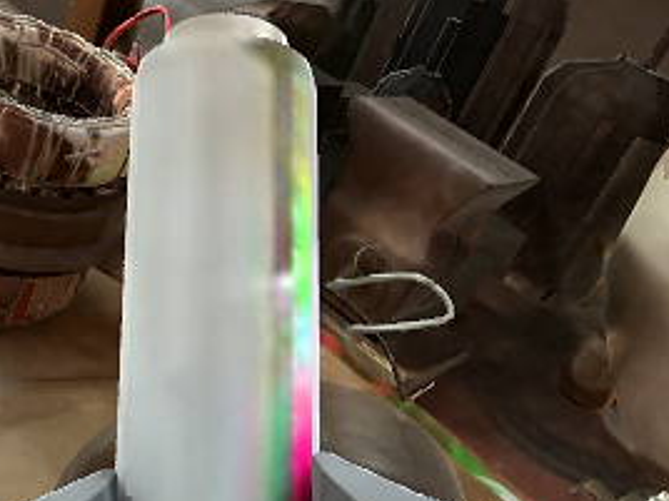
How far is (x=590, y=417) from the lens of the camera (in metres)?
0.640

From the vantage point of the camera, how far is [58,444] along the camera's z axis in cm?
26.8

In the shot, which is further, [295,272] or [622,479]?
[622,479]

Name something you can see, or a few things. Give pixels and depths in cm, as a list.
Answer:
- white thread roll (195, 185): 10.7 cm

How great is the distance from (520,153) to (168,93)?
0.687 m

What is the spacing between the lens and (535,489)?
0.531m

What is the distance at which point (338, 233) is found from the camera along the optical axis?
53.9cm

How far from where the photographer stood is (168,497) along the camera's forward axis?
0.322ft

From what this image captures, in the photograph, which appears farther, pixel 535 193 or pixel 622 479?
pixel 535 193

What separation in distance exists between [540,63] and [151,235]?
754 millimetres

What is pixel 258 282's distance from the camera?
10.5cm

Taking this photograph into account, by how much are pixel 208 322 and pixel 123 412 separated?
1.6 cm

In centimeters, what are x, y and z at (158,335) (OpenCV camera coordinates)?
(-2.1, 1.0, 10.4)

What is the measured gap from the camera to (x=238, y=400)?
0.101m

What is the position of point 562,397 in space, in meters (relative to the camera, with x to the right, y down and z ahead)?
(0.161, 0.105, 0.648)

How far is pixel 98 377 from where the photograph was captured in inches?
11.97

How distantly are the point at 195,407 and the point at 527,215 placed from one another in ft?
2.249
